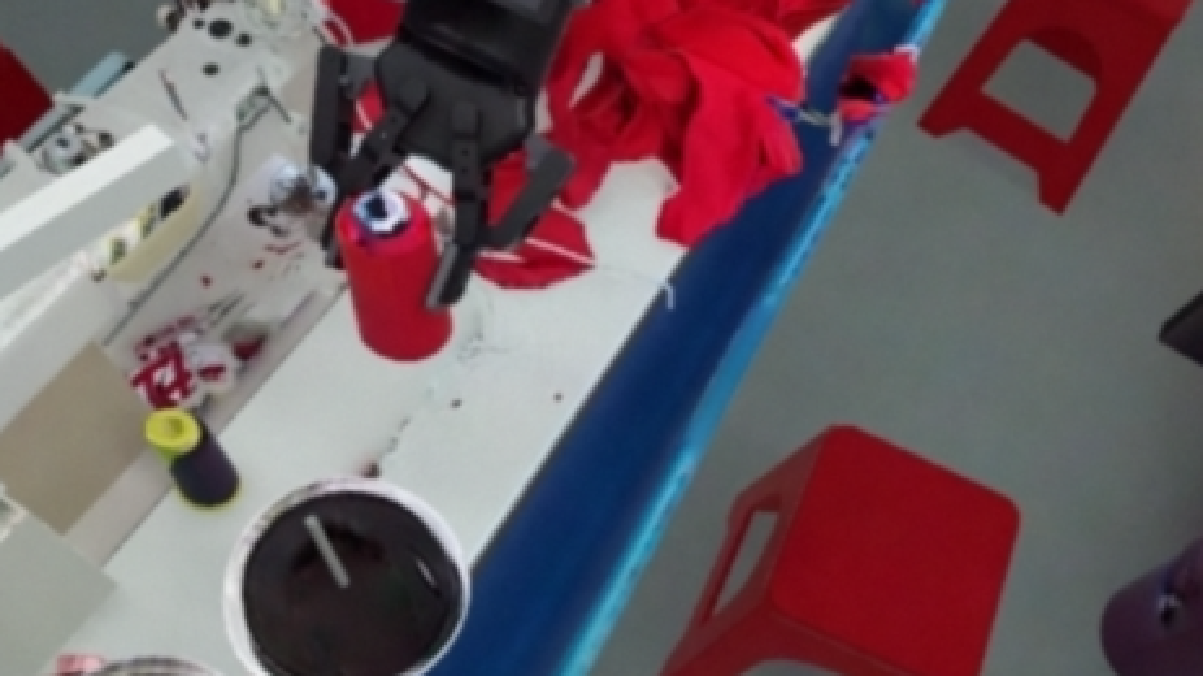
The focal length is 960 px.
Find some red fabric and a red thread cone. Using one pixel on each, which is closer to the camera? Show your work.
Red fabric: at (744, 123), depth ≈ 98.3 cm
Red thread cone: at (375, 222), depth ≈ 46.4 cm
Depths: 46.4 < 98.3
Answer: red thread cone
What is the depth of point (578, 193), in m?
0.949
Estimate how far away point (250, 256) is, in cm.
87.8
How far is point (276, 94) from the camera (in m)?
0.717
